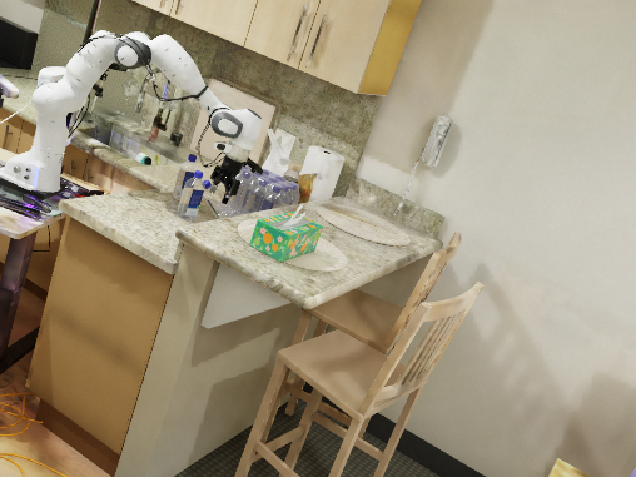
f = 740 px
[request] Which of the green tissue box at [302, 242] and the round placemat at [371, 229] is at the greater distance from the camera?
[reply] The round placemat.
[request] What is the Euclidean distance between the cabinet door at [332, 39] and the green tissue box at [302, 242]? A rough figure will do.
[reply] 3 ft.
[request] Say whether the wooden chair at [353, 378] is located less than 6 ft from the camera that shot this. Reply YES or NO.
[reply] NO.
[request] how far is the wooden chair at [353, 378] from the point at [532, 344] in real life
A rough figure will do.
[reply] 3 ft.
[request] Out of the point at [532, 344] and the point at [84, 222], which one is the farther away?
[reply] The point at [532, 344].
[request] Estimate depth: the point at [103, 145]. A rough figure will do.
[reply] 11 ft.
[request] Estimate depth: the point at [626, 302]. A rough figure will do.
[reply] 9 ft.
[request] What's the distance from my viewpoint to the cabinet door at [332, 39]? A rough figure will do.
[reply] 10 ft.
